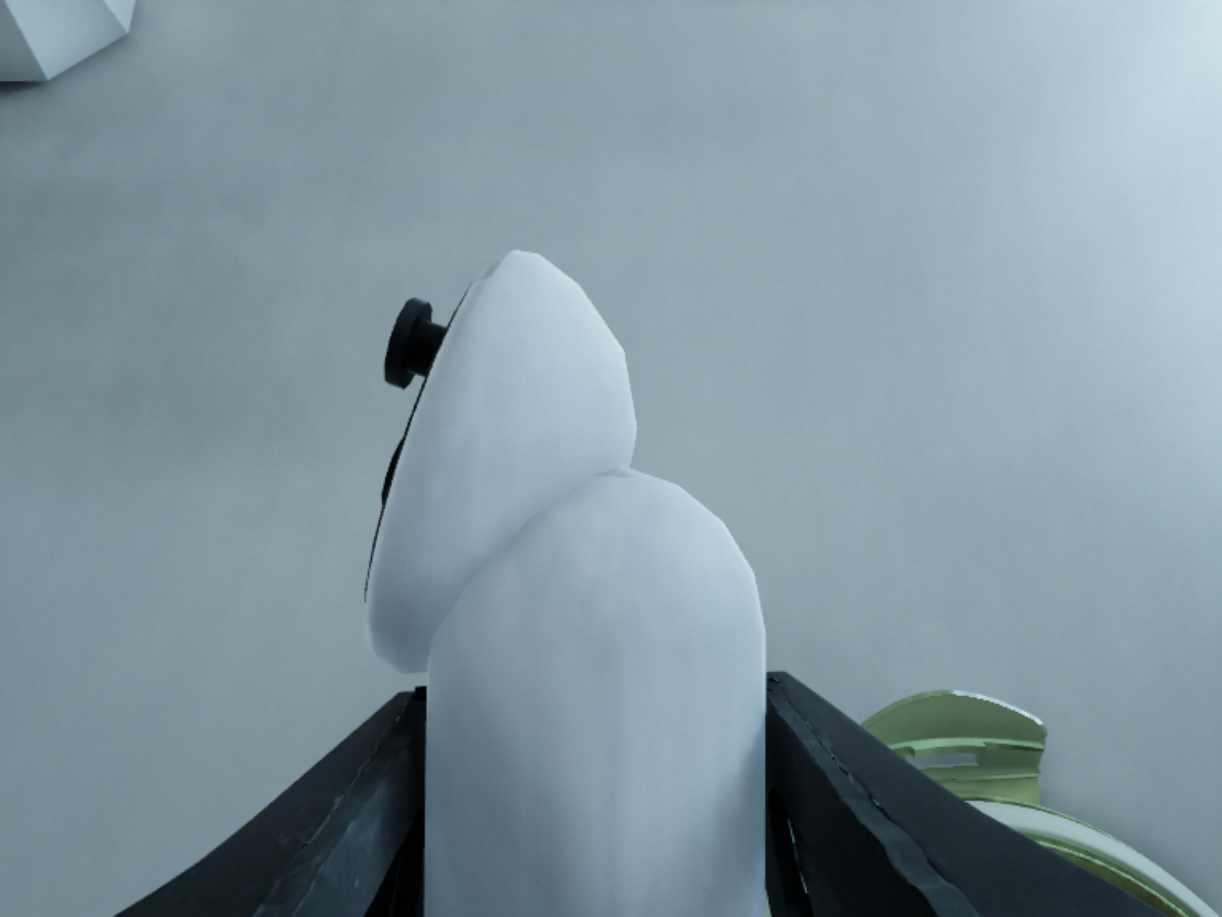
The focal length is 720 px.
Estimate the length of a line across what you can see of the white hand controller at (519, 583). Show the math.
Actual span ≈ 4.1 cm
Edge pixels: (365, 583), (755, 583)
Span in the image = 755 - 365 = 390 px
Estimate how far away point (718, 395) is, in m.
0.236
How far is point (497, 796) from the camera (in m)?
0.067
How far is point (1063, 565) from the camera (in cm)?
22.1
